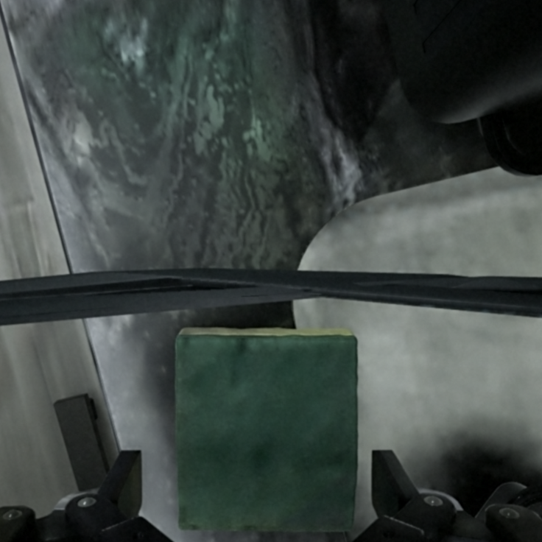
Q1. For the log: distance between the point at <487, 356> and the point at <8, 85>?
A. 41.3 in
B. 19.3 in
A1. A

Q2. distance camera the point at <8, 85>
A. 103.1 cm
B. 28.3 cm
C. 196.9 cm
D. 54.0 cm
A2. A

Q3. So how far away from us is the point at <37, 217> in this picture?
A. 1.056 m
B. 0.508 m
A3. A

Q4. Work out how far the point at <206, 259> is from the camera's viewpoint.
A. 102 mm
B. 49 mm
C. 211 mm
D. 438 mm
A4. C

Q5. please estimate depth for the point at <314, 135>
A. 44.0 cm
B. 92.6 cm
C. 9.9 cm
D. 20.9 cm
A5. D

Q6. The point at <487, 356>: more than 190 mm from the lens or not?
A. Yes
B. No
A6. A

